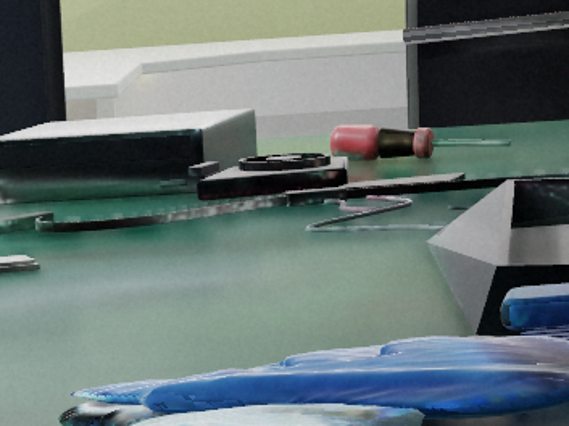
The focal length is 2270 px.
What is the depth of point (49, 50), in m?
2.399
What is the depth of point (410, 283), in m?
1.022
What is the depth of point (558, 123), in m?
1.883
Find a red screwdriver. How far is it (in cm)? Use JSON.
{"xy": [347, 136], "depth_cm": 164.7}
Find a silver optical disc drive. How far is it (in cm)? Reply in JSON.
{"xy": [89, 167], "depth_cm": 150.7}
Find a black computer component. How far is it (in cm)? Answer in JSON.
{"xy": [273, 178], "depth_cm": 145.0}
